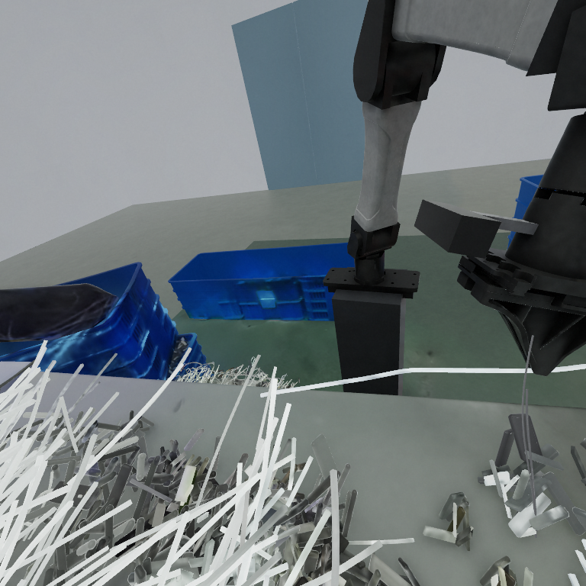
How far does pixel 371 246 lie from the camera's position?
535 mm

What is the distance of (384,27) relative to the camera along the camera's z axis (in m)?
0.307

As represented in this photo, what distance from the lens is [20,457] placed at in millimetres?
153

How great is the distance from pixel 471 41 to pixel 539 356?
27.9cm

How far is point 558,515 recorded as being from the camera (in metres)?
0.225

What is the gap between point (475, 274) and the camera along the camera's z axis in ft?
0.798

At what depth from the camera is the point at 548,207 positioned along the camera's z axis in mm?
208

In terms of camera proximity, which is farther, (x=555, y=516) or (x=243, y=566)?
(x=555, y=516)

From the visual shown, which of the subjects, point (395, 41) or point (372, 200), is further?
point (372, 200)

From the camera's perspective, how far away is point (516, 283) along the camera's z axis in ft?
0.666

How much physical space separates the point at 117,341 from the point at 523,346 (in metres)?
0.944

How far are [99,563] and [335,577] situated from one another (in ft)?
0.486

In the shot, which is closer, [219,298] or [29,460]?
[29,460]

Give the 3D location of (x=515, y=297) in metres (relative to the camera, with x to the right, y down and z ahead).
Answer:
(0.172, 0.004, 0.222)

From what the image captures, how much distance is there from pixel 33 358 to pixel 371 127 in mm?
1001

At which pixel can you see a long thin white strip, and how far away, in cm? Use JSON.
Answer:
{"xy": [421, 370], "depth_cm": 29.3}

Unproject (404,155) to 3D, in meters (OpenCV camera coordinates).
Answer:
(0.166, -0.205, 0.430)

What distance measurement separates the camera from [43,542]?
0.197 m
